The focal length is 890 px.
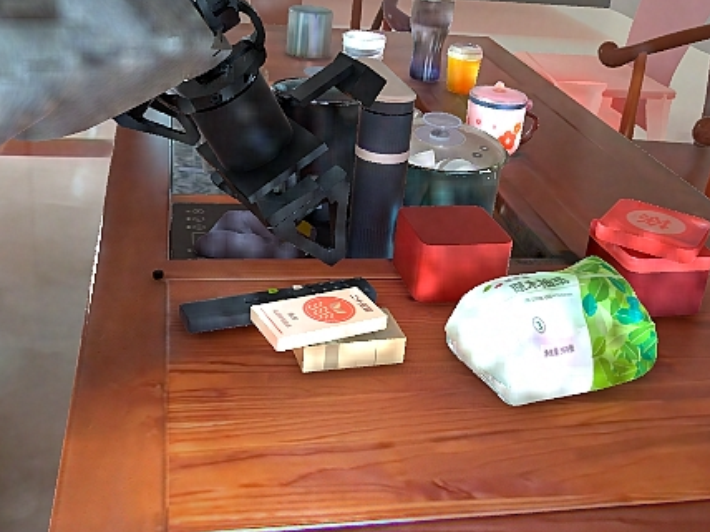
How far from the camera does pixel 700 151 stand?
2.18 metres

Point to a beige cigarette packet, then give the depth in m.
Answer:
(372, 345), 0.736 m

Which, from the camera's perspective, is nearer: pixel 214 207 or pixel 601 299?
pixel 601 299

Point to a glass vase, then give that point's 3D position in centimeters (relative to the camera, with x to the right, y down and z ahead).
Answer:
(425, 53), at (12.5, -37.8, 157.4)

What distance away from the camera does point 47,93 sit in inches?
16.05

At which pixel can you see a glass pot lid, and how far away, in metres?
(448, 145), 1.008 metres

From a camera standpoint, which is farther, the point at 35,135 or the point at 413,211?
the point at 413,211

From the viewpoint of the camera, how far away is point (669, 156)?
83.69 inches

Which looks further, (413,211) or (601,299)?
(413,211)

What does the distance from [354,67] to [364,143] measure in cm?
27.0

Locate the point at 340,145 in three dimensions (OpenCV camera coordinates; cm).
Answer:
(-1.6, -14.3, 104.8)

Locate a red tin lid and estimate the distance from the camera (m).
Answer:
(616, 226), 0.849 m

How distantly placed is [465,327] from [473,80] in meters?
0.88

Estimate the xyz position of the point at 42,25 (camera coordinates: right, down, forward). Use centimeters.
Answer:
(-13.7, -10.6, 39.3)

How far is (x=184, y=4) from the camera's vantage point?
1.653 feet

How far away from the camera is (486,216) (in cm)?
89.5

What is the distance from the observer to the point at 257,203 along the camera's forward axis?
61.5cm

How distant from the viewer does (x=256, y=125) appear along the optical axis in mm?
604

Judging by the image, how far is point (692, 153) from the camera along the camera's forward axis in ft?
7.10

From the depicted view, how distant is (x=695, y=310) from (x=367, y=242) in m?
0.34

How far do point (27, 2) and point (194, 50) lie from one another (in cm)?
12.5
